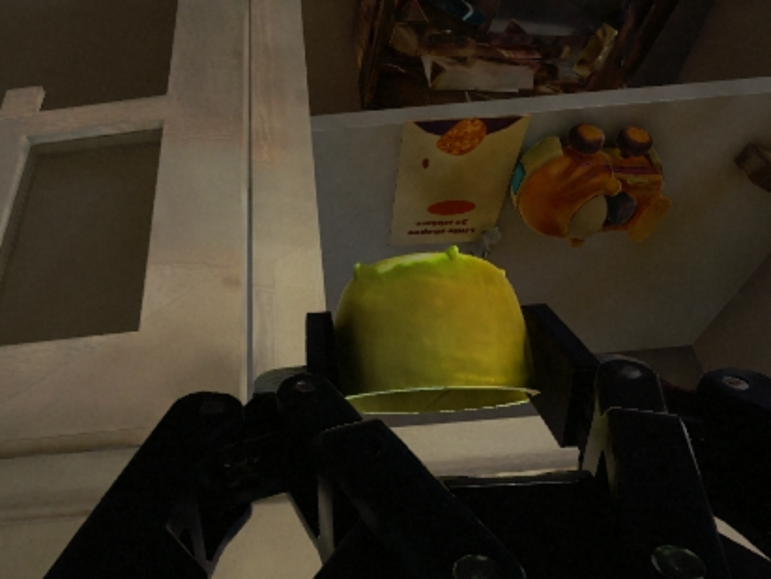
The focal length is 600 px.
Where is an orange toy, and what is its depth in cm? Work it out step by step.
Location: (569, 192)
Endpoints: (584, 123), (594, 233)
Size in pixels = √((594 − 584)² + (233 − 123)²) = 110 px
Actual size ≈ 8.9 cm
Distance from the camera = focal length × actual size ÷ size in pixels = 600 × 8.9 ÷ 110 = 48.5 cm
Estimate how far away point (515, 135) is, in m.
0.506
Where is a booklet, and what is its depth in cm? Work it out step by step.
Location: (468, 163)
Endpoints: (396, 172), (506, 185)
Size in pixels = √((506 − 396)² + (185 − 172)²) = 111 px
Actual size ≈ 10.4 cm
Distance from the camera = focal length × actual size ÷ size in pixels = 600 × 10.4 ÷ 111 = 56.2 cm
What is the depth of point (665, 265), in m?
0.672
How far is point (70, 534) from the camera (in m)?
0.270
